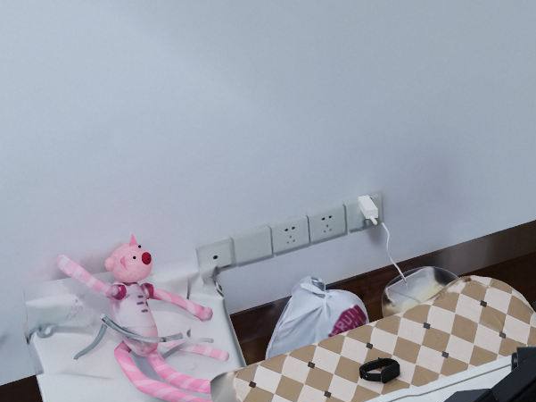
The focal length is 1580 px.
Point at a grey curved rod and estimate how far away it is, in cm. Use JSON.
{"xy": [178, 336], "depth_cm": 334.7}
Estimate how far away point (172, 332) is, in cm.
347.6
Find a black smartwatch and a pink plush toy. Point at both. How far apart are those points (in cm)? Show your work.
Black smartwatch: at (392, 372), depth ≈ 296.3 cm
Pink plush toy: at (141, 322), depth ≈ 338.6 cm
Offset across the image ≈ 51.9 cm
Depth offset = 338.6 - 296.3 = 42.3 cm
Straight-line distance = √(offset across the image² + depth offset²) = √(51.9² + 42.3²) = 67.0 cm
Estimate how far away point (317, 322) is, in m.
3.492
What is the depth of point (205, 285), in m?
3.560
